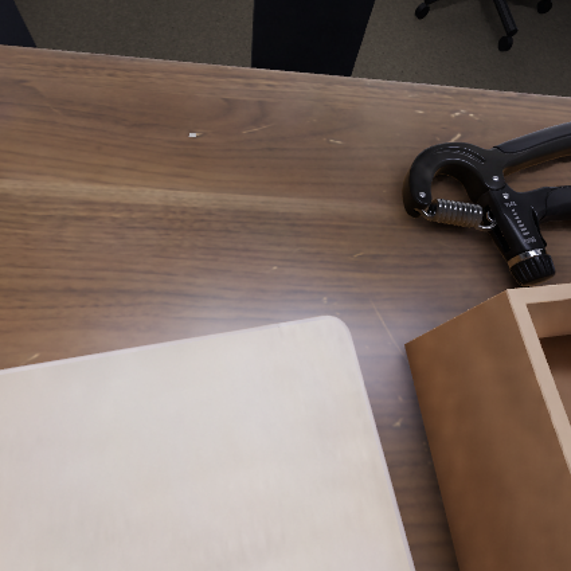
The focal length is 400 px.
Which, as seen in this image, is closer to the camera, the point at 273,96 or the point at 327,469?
the point at 327,469

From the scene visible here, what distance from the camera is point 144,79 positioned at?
0.884 ft

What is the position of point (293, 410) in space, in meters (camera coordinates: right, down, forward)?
(0.002, 0.029, 0.096)

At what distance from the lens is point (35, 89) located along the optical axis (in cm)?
25.6

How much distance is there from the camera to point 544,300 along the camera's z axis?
0.455 ft

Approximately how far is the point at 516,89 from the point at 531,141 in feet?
5.469

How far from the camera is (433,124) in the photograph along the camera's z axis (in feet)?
0.936

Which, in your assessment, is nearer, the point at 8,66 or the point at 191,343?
the point at 191,343

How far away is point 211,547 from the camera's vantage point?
0.084 m

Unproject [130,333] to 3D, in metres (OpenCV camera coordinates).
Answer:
(-0.080, 0.025, 0.207)

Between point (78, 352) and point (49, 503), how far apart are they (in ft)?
0.428

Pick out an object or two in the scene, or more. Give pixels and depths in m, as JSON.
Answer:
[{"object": "black grip strengthener", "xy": [481, 178], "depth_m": 0.248}]

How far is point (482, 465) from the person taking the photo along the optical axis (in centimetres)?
16.1

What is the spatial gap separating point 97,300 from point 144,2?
5.819 feet

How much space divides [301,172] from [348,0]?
0.338m

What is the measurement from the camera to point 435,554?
0.619ft

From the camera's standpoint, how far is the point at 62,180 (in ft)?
0.769

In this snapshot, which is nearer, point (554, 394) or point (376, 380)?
point (554, 394)
